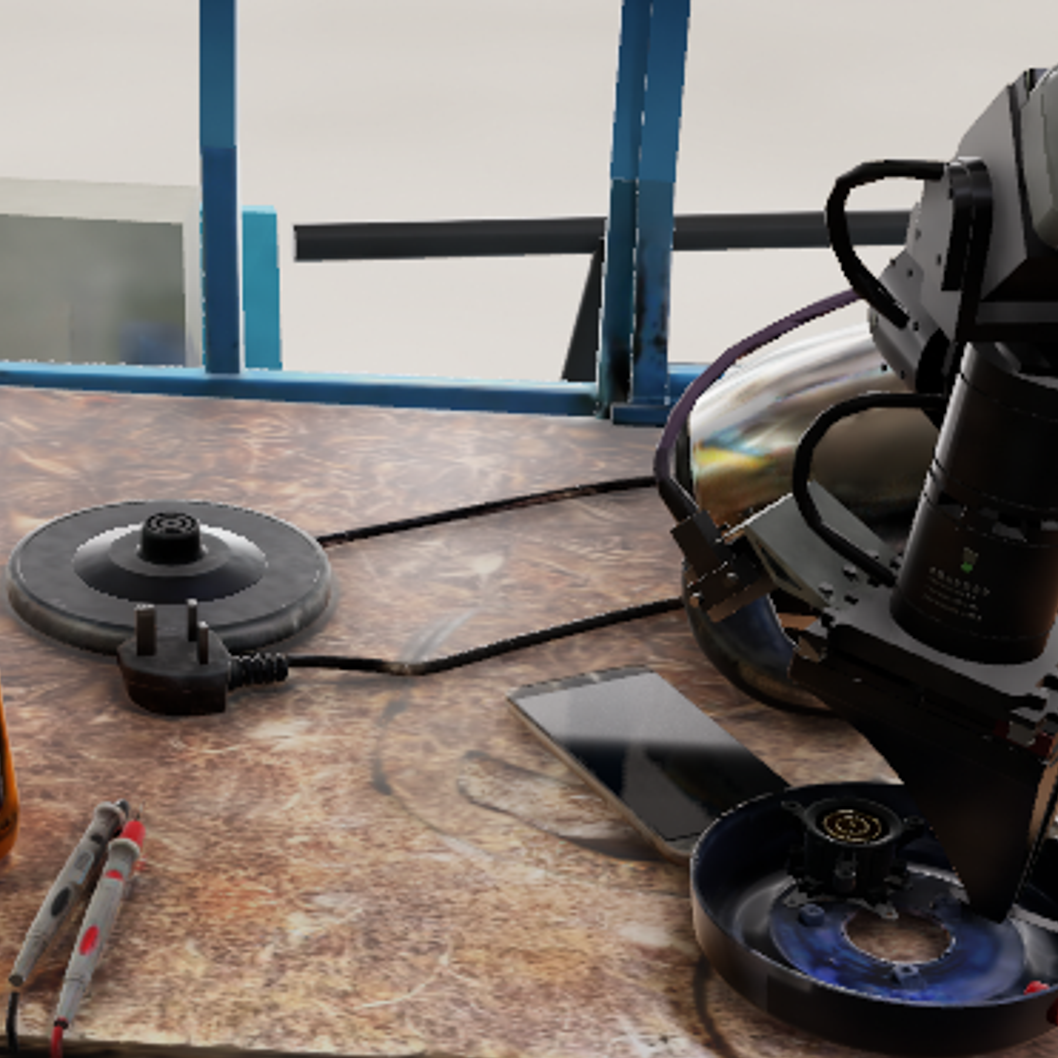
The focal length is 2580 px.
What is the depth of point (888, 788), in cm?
99.5
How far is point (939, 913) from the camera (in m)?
0.951
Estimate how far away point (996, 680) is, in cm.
88.4
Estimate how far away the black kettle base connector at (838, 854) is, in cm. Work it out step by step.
True size ≈ 4.3 cm
Endpoints: (790, 847), (906, 864)
Apparent size = √((906 − 790)² + (864 − 847)²) = 117 px
Depth = focal length × true size / apparent size = 2580 × 4.3 / 117 = 94.8 cm
